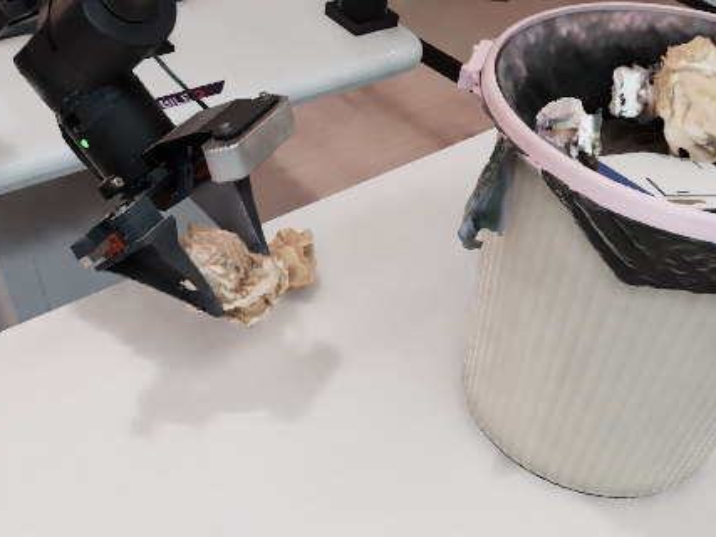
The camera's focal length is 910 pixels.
Question: How far back from the round pink-rimmed container seen at column 567, row 168 is the crumpled paper trash seen at column 250, row 302 along the optical axis? Tell me briefly.
Answer: My estimate is 135 mm.

Question: How far back from the spot at column 586, row 230 is the spot at column 339, row 138 along the optical axis? Tell me briefly.
Answer: My estimate is 1825 mm.

Question: How far back from the spot at column 262, row 316 is the spot at column 15, row 225 along the optical axis? Tell me briefly.
Answer: My estimate is 466 mm.

Question: How far back from the spot at column 181, row 252 is the spot at column 374, row 125 along the optical axis? Tell me briefly.
Answer: My estimate is 1803 mm.

